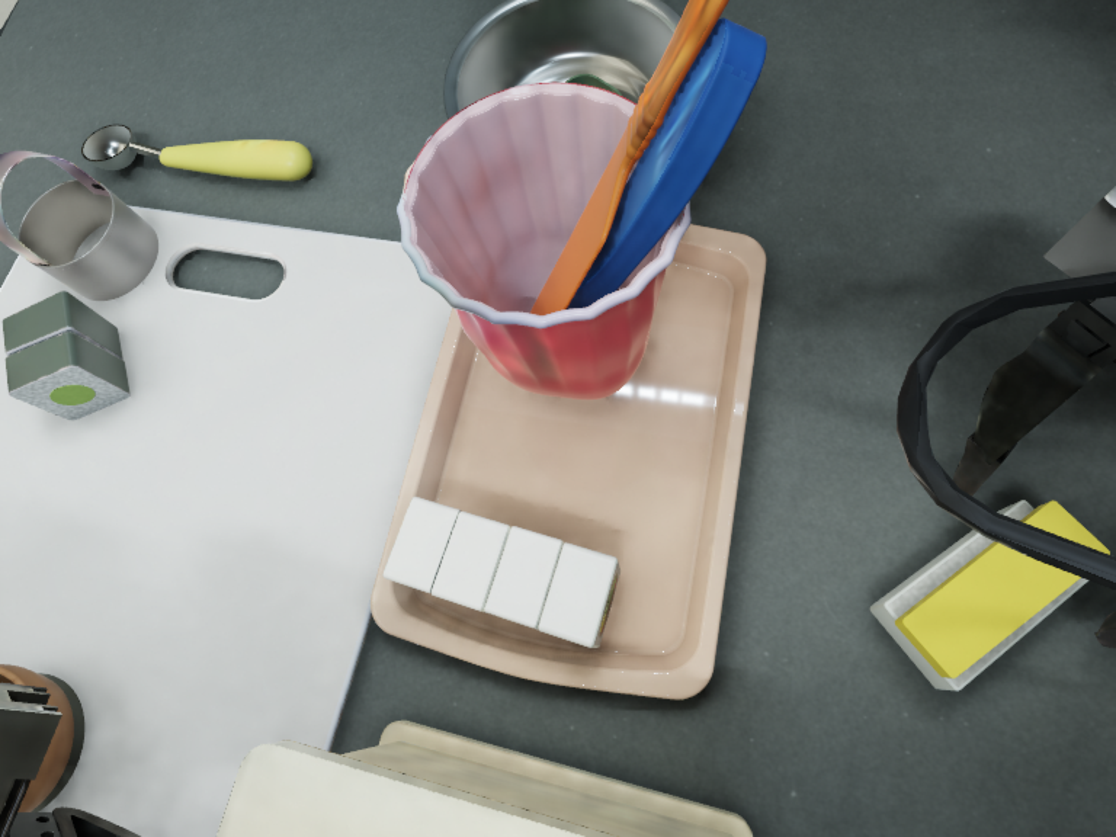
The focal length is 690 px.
Measured end to end, the white block located at 518,574 is approximately 1.3 in.
A grasp on the white block located at 518,574 requires a jaw opening of about 0.8 in.
The range from the camera to the grey-green block located at 66,385 is 13.0 in.
The z-distance from the camera to the silver metal biscuit cutter located at 48,244 is 14.8 in.
